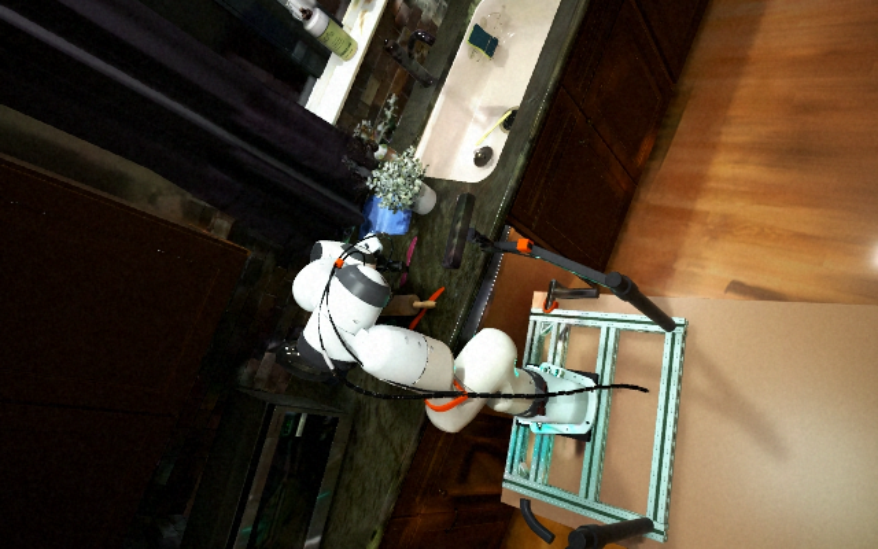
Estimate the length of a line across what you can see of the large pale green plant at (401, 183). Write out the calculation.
True span ≈ 19.6 cm
Endpoints: (390, 162), (418, 213)
Span in the image = √((418 - 390)² + (213 - 162)²) = 58 px
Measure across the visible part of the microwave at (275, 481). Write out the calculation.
True span ≈ 38.5 cm
Endpoints: (205, 463), (331, 496)
Span in the image = √((331 - 205)² + (496 - 463)²) = 130 px
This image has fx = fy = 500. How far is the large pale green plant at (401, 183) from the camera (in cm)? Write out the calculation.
Distance from the camera = focal length · true span / span in the image = 500 · 19.6 / 58 = 169.0 cm
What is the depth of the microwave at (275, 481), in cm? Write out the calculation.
Distance from the camera = focal length · true span / span in the image = 500 · 38.5 / 130 = 148.1 cm
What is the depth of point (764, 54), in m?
2.05
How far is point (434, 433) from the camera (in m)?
1.52
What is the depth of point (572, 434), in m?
1.25
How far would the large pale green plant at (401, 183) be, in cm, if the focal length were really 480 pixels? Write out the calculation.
Distance from the camera = focal length · true span / span in the image = 480 · 19.6 / 58 = 162.2 cm
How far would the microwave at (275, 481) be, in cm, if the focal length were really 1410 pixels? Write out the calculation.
Distance from the camera = focal length · true span / span in the image = 1410 · 38.5 / 130 = 417.6 cm
